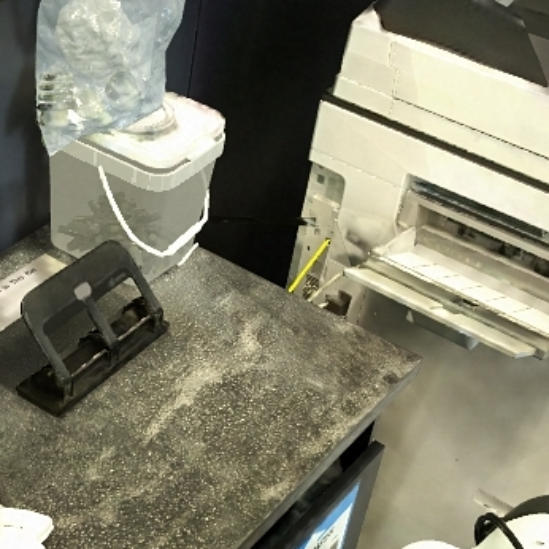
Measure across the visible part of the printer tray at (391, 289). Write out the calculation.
True size ≈ 29.1 cm
Opposite edges: (351, 269), (528, 355)
Apparent size = √((528 − 351)² + (355 − 269)²) = 197 px
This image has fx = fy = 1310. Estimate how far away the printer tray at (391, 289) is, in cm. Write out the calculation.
Distance = focal length × true size ÷ apparent size = 1310 × 29.1 ÷ 197 = 193.5 cm
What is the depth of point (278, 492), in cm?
170.9
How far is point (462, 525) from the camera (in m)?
2.49
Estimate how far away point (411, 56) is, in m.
2.13
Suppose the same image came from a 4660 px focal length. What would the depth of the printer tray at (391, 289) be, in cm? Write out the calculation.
Distance = focal length × true size ÷ apparent size = 4660 × 29.1 ÷ 197 = 688.4 cm
